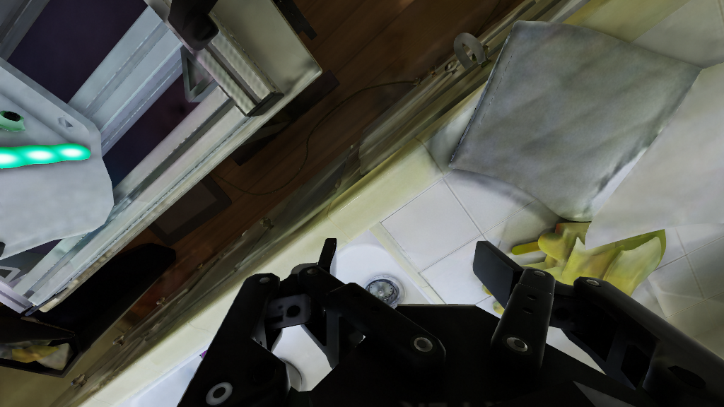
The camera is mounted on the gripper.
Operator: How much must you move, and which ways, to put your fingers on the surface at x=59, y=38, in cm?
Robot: 35.0 to the left, 17.0 up, 16.0 forward
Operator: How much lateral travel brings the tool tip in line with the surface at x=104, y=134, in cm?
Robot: 31.1 to the left
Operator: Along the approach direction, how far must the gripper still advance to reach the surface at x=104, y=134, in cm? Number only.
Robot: 14.1
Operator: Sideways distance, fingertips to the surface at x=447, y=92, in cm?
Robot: 13.7 to the right
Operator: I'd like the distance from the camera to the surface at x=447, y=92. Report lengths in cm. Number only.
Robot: 46.9
